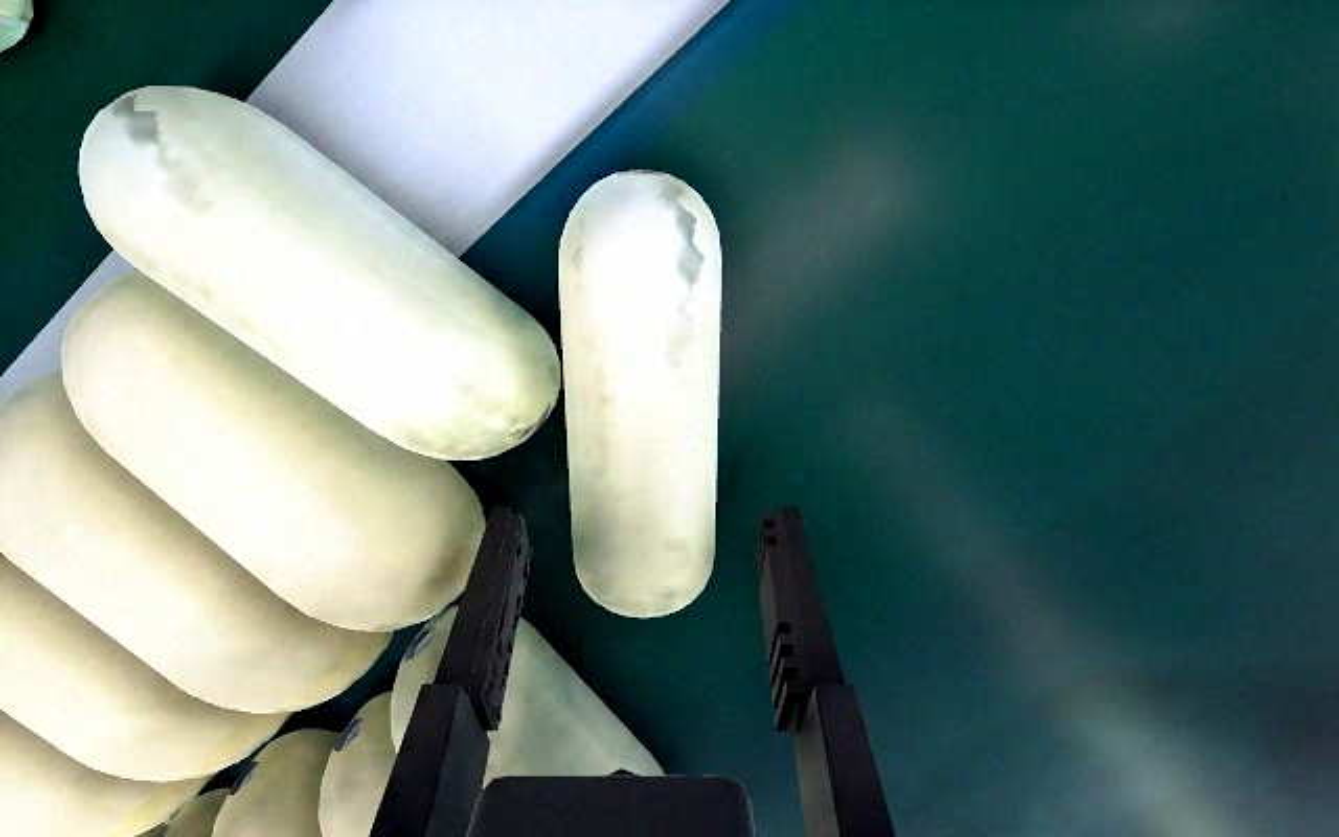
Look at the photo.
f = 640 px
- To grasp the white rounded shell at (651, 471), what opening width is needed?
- 2.8 centimeters
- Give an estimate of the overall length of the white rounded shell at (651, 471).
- 8.6 centimeters
